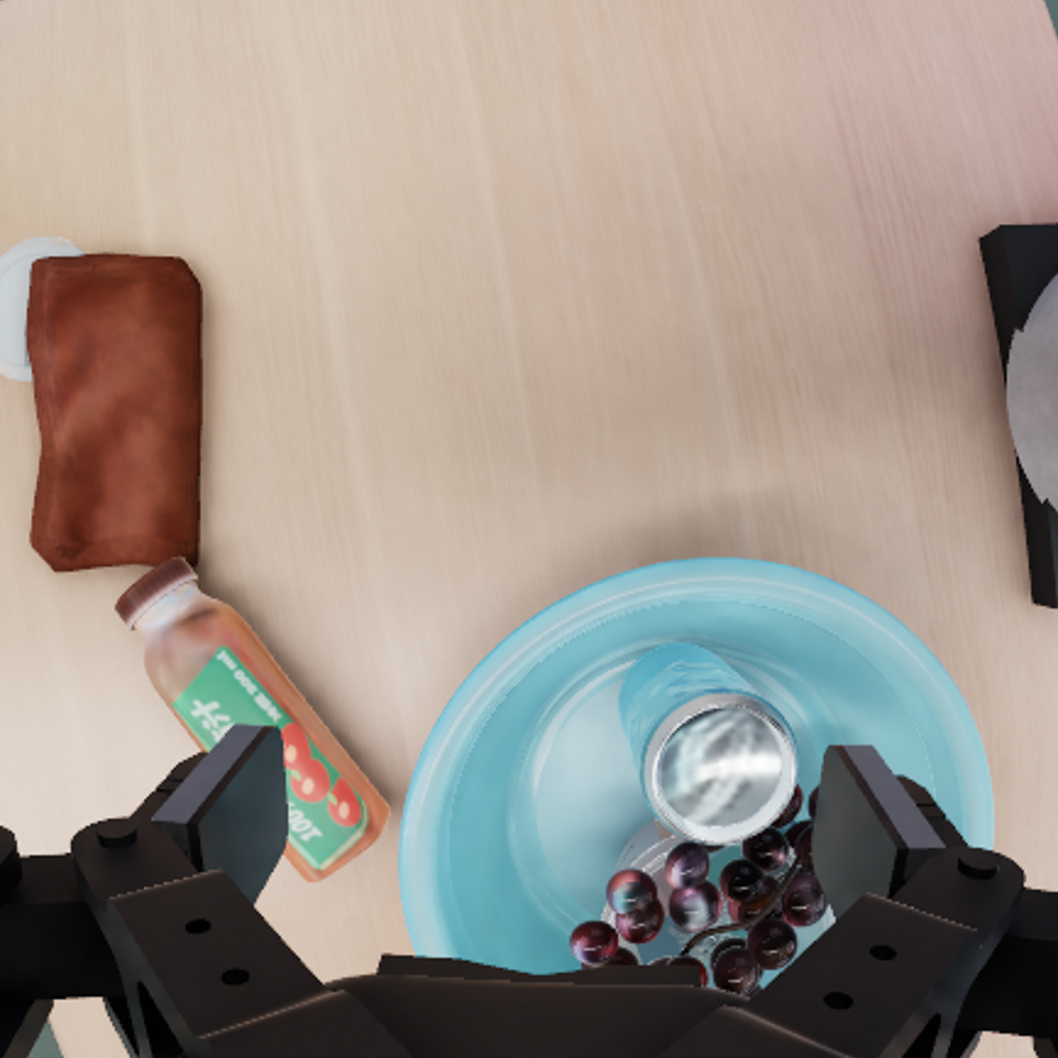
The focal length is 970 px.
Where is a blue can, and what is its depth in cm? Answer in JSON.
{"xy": [734, 753], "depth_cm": 30.6}
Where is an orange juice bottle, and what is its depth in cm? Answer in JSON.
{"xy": [196, 678], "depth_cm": 37.4}
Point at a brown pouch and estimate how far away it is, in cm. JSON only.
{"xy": [91, 406], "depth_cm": 39.4}
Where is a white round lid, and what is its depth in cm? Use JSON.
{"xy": [1, 318], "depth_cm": 40.2}
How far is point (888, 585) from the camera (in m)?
0.41
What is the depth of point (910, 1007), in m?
0.07
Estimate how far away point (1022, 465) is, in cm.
38.2
